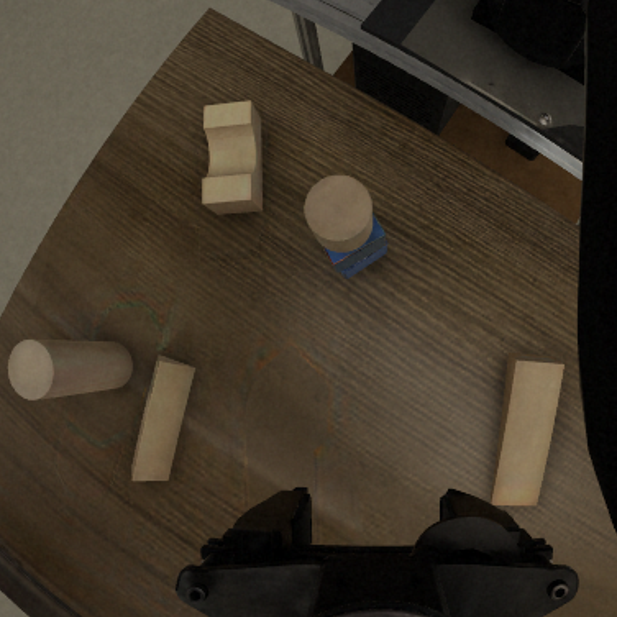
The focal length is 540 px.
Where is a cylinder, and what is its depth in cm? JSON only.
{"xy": [338, 210], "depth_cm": 22.7}
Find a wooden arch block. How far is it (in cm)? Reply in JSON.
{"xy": [235, 123], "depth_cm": 29.3}
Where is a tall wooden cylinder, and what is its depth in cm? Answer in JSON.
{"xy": [41, 365], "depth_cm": 21.6}
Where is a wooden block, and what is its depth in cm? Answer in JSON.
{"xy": [525, 407], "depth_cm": 28.9}
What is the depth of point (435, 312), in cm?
31.1
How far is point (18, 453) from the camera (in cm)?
29.8
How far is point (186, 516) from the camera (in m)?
0.295
